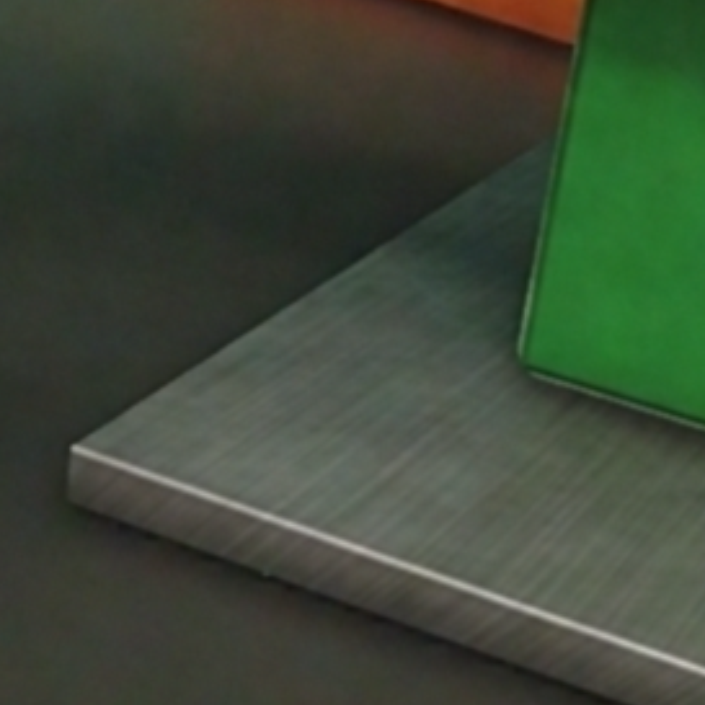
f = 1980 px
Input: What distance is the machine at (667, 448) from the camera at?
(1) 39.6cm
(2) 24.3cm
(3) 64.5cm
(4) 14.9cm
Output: (2) 24.3cm
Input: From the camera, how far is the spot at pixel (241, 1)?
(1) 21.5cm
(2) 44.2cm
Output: (2) 44.2cm
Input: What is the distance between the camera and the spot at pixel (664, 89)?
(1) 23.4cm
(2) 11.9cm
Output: (1) 23.4cm
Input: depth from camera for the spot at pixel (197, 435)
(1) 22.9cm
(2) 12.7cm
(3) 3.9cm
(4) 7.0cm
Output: (1) 22.9cm
